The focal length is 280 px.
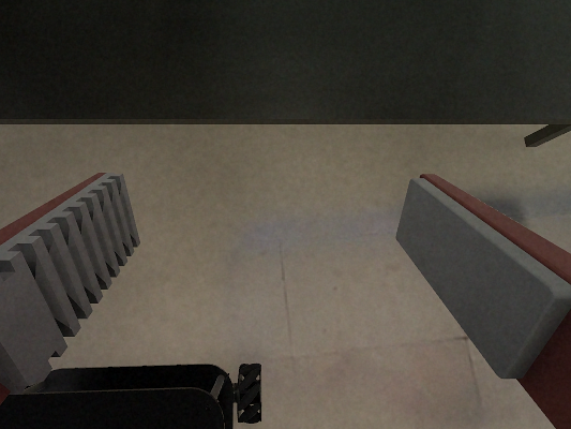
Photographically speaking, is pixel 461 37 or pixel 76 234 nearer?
pixel 76 234

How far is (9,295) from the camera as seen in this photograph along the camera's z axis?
3.6 cm

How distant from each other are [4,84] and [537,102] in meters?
1.621

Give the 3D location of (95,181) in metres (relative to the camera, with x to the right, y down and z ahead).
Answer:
(-0.042, -0.007, 0.061)

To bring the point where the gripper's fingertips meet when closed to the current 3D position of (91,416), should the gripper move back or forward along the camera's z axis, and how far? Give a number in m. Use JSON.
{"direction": "forward", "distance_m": 0.522}

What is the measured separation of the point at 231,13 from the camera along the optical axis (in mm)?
909

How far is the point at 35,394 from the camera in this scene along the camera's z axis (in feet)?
1.957

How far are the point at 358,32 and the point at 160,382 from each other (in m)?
1.211

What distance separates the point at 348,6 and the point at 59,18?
3.041 feet

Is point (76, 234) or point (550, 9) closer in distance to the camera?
point (76, 234)

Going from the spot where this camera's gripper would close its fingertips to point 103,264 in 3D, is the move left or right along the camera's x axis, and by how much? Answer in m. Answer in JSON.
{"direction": "left", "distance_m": 0.034}

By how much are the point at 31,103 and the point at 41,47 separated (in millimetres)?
190

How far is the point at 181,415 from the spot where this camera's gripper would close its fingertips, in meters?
0.728

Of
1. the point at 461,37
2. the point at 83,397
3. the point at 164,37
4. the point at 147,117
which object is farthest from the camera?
the point at 461,37

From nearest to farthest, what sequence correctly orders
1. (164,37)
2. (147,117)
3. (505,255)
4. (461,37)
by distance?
(505,255), (147,117), (164,37), (461,37)

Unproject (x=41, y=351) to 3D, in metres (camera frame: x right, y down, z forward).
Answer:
(-0.037, 0.021, 0.042)

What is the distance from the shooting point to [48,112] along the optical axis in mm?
800

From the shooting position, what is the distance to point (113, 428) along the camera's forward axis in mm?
595

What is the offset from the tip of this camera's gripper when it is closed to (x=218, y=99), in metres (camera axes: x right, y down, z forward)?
(-0.201, -0.346, 0.771)

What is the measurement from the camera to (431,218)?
0.207ft

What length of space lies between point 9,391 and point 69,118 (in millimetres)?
1012

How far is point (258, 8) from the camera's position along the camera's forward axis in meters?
0.920

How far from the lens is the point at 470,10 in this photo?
0.972 m

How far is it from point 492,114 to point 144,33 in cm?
110.9

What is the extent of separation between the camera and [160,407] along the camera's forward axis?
0.609 metres

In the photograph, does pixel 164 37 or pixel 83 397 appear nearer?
pixel 83 397

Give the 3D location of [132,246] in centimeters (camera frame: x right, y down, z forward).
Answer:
(-3.9, 0.8, 7.1)
